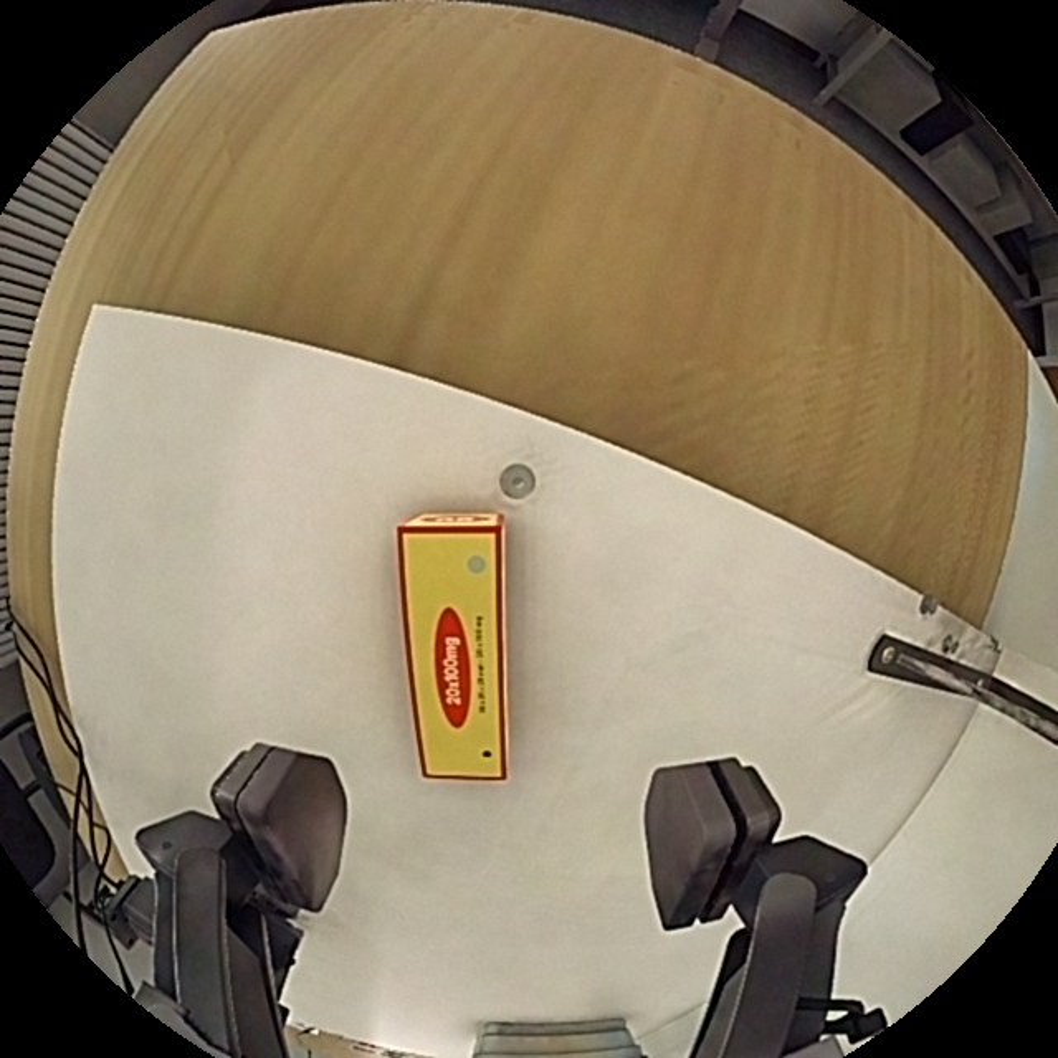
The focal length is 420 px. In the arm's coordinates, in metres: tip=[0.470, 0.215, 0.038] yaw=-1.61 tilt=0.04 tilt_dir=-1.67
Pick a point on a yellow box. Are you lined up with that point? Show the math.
Yellow box: at (448, 705)
Going straight down, the gripper lands at: (494, 729)
Gap right in the image ≈ -0.012 m
Gap up in the image ≈ 0.010 m
Image right, in the arm's axes = (cos(yaw), sin(yaw)) = (cos(-1.61), sin(-1.61)) = (-0.039, -0.999)
Image up, in the arm's axes = (-sin(yaw), cos(yaw)) = (0.999, -0.039)
Move = gap right × image right + gap up × image up = -0.012 × (-0.039, -0.999) + 0.010 × (0.999, -0.039) = (0.010, 0.012) m
Goal = tip + move = (0.470, 0.215) + (0.010, 0.012) = (0.480, 0.227) m
Distance to move = √(0.010² + 0.012²) = 0.016 m
Lined up (within 0.02 m)? 0.016 < 0.02, so yes
